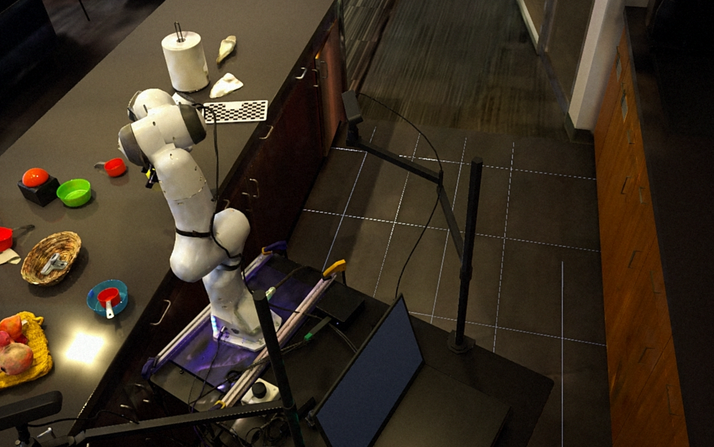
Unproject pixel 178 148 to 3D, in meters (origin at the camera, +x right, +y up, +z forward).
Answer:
(-0.446, 0.186, 1.532)

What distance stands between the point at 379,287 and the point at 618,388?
119.6cm

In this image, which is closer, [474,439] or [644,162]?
[474,439]

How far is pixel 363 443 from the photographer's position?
4.955ft

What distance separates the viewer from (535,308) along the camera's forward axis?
9.785 feet

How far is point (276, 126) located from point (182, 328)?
1097 millimetres

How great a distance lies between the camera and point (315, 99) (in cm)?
344.0

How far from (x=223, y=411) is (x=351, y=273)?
1.838 m

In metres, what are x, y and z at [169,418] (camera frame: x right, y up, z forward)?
(-0.418, -0.434, 1.366)

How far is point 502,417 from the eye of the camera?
158.6cm

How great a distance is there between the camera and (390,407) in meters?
1.586

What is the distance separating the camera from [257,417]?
1715mm

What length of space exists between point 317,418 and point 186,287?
102.3cm

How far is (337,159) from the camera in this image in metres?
3.883

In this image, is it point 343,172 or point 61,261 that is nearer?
point 61,261

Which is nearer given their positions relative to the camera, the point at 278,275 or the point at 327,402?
the point at 327,402

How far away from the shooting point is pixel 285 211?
318.9cm
